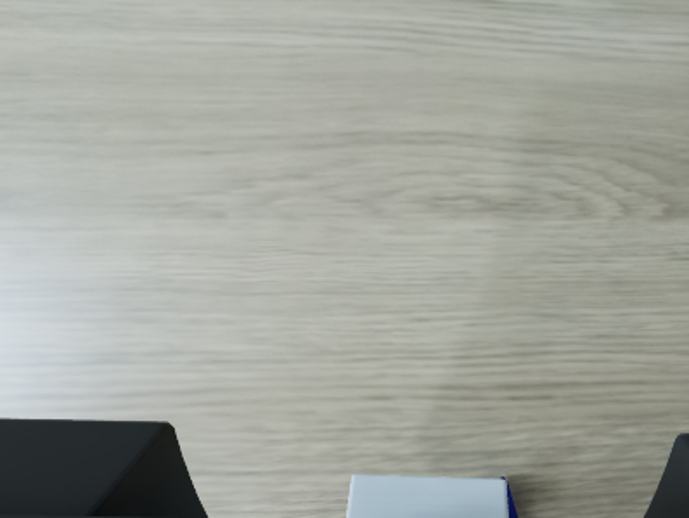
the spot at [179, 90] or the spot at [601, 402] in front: The spot at [601, 402].
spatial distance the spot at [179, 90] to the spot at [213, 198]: 4.8 cm.
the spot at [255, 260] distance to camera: 20.9 cm.
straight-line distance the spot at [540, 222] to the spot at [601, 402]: 7.1 cm.
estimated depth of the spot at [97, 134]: 22.6 cm.
